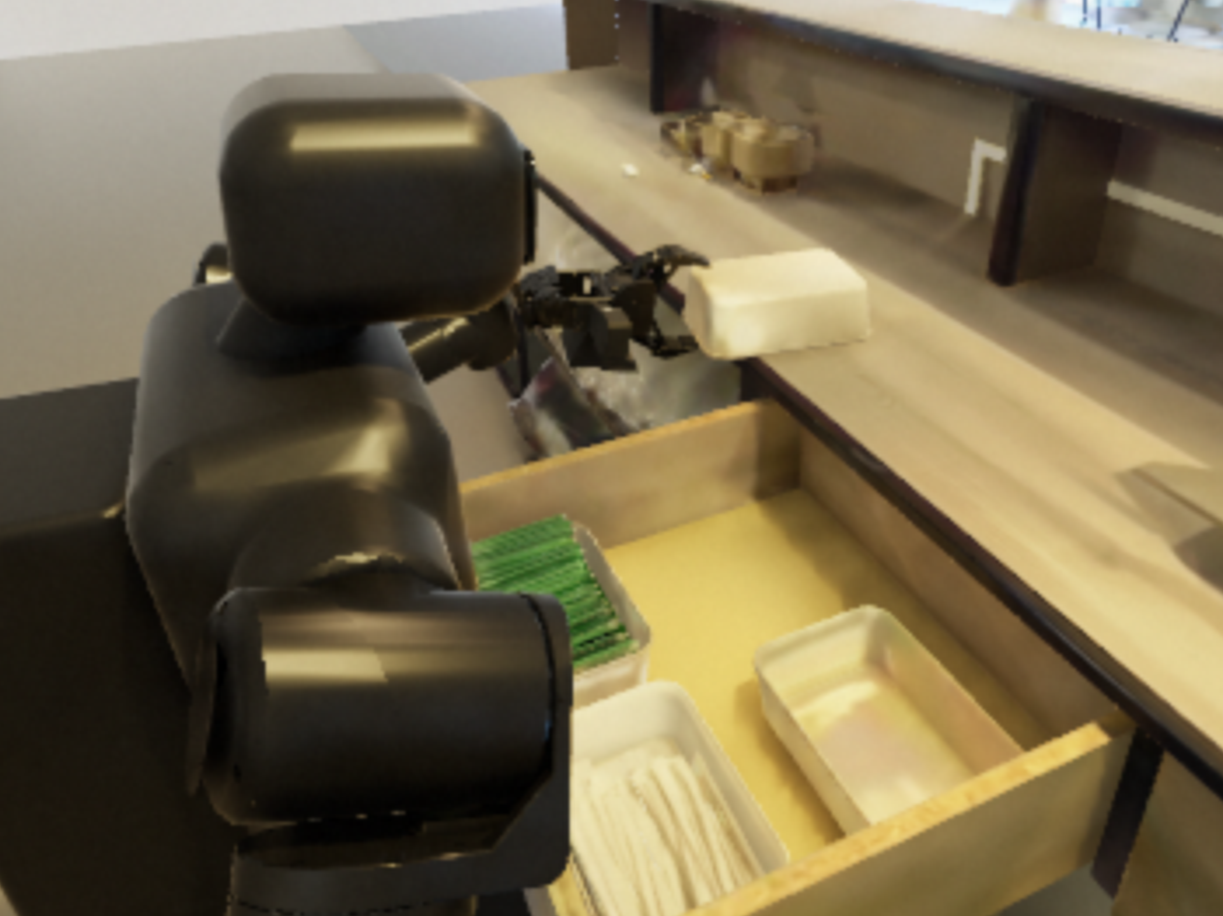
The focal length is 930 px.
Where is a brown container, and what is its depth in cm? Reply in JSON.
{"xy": [753, 148], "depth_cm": 164.7}
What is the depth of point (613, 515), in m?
1.116
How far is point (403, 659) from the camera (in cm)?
35.4
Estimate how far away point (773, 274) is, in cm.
118.8
